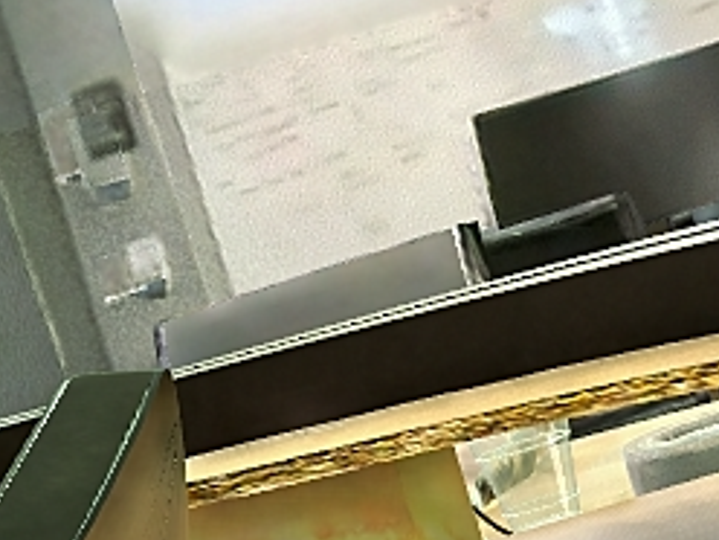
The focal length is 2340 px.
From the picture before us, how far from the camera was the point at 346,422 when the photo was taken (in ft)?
1.76

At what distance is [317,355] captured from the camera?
21.42 inches

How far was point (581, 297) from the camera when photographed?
50.1 cm

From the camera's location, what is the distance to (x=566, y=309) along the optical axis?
0.50 m

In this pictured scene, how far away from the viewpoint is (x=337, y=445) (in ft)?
1.66

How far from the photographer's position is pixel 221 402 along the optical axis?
55.8cm

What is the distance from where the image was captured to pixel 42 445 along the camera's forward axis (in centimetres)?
13.6

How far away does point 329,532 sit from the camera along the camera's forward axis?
552mm

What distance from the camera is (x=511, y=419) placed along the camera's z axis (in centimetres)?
48.5
